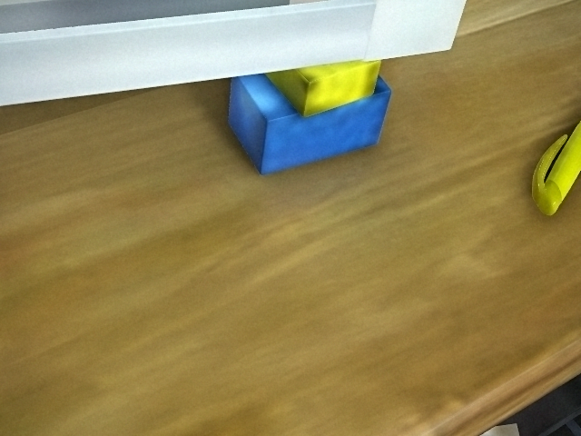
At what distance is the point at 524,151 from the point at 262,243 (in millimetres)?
141

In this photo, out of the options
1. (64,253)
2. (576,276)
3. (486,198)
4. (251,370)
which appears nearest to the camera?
(251,370)

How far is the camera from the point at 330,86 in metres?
0.317

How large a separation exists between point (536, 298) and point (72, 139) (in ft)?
0.681

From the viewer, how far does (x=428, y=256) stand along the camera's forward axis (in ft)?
1.067

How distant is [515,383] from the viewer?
11.49 inches

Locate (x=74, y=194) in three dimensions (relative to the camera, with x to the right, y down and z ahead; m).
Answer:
(-0.089, -0.010, 0.326)

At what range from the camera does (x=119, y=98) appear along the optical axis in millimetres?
367

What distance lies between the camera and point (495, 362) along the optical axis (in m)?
0.295

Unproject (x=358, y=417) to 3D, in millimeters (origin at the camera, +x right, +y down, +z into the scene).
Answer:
(23, 69, 273)

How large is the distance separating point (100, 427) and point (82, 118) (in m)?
0.152

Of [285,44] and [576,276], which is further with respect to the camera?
[576,276]

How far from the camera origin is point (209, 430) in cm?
26.4

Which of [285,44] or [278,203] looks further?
[278,203]

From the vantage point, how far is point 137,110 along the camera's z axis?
36.3 cm

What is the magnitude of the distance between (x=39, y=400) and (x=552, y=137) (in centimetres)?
26.3

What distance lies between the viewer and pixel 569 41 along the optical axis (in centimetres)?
44.1
